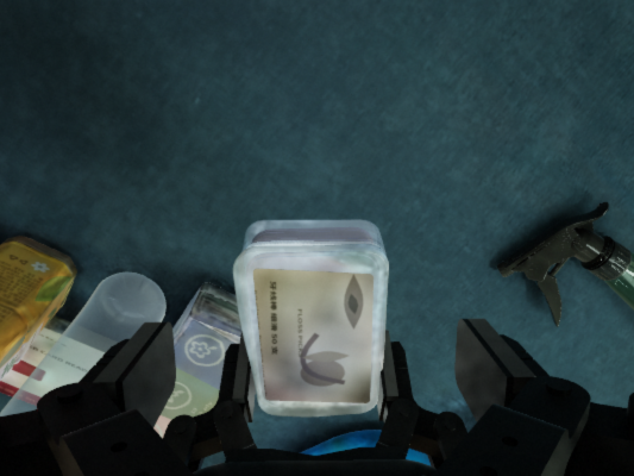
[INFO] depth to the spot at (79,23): 31 cm
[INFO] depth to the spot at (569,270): 39 cm
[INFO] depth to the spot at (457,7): 30 cm
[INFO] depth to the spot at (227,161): 35 cm
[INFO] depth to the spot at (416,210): 36 cm
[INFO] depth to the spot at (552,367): 43 cm
